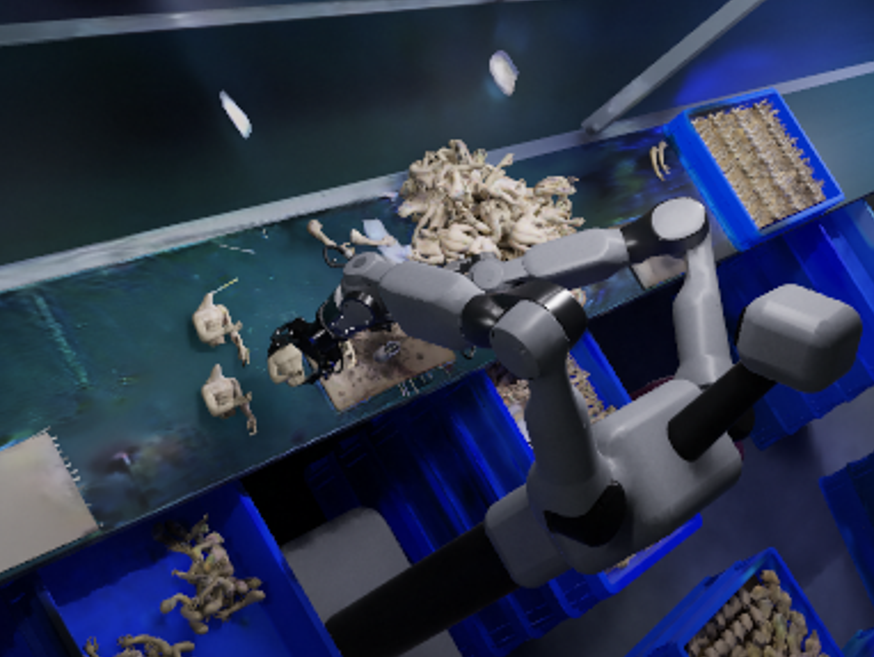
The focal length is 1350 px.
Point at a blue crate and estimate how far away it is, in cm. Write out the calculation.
Location: (705, 181)
Endpoints: (715, 103), (793, 228)
Apparent size = sqrt((793 - 715)^2 + (228 - 103)^2) = 147 px
Real size ≈ 39.8 cm
Distance from the camera = focal length * real size / apparent size = 1350 * 39.8 / 147 = 365.5 cm
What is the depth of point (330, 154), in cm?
263.3
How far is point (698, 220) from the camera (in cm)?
237.6
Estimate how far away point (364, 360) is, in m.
2.395
